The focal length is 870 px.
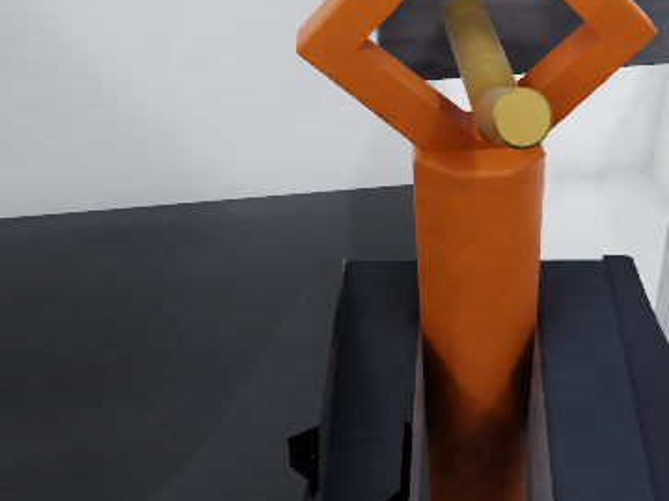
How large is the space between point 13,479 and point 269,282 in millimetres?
154

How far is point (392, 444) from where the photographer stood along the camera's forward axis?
0.091 meters

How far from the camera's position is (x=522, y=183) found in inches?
3.50

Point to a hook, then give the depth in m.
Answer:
(474, 323), 0.099 m

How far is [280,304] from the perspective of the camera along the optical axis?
46.4 centimetres

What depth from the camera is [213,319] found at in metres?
0.461

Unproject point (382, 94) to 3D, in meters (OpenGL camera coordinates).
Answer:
(0.005, 0.016, -0.087)

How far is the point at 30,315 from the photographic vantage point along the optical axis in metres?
0.478

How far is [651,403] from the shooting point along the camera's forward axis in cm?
9.1

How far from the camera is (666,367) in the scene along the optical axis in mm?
95

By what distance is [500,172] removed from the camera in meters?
0.087

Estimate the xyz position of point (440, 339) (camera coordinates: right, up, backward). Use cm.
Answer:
(1.3, -1.1, -10.4)

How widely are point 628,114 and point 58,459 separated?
1.164ft
